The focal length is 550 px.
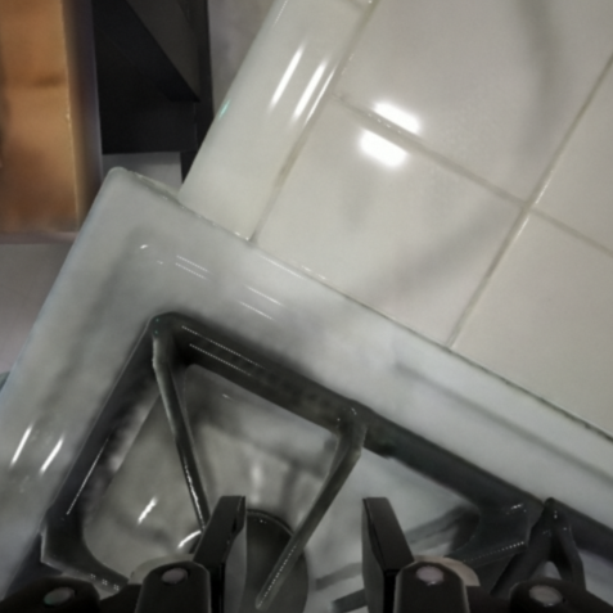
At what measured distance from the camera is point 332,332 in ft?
0.921

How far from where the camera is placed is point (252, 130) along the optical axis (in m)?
0.264

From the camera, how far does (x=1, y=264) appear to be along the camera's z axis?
1183 millimetres

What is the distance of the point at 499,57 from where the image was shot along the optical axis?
0.262 m

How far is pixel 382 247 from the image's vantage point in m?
0.274

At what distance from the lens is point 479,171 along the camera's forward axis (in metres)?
0.269

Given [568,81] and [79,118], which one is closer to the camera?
[568,81]

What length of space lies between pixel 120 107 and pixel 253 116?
885mm

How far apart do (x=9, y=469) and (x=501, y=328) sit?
0.264m

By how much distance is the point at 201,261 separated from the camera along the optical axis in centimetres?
27.3

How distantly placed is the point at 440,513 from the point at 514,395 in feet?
0.280

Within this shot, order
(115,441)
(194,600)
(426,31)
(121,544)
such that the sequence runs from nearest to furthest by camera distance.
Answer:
1. (194,600)
2. (426,31)
3. (115,441)
4. (121,544)

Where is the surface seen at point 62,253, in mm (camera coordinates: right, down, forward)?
(-523, -113, 1181)

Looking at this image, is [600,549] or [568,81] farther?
[600,549]

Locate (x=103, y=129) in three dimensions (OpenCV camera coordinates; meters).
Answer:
(-0.383, -0.334, 1.041)

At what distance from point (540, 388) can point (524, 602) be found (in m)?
0.212

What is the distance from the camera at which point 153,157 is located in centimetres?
115.7
